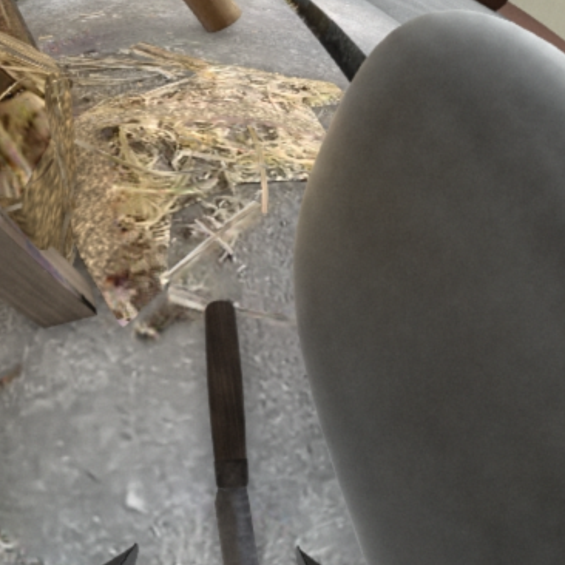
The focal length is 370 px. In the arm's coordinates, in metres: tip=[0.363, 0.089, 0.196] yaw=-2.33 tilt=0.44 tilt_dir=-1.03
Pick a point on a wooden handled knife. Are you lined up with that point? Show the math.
Wooden handled knife: pixel (233, 414)
Where the gripper would land: (199, 522)
Error right in the picture ≈ 0.021 m
Error up in the picture ≈ 0.077 m
Picture right, in the arm's axes = (cos(yaw), sin(yaw)) = (cos(-2.33), sin(-2.33)) = (-0.688, -0.725)
Picture up, in the arm's axes = (-sin(yaw), cos(yaw)) = (0.725, -0.688)
Move = error right × picture right + error up × picture up = 0.021 × (-0.688, -0.725) + 0.077 × (0.725, -0.688) = (0.041, -0.068) m
Target = tip + move = (0.363, 0.089) + (0.041, -0.068) = (0.404, 0.021) m
Length of the move = √(0.041² + (-0.068)²) = 0.079 m
Lined up (within 0.02 m)? 0.079 ≥ 0.02, so no
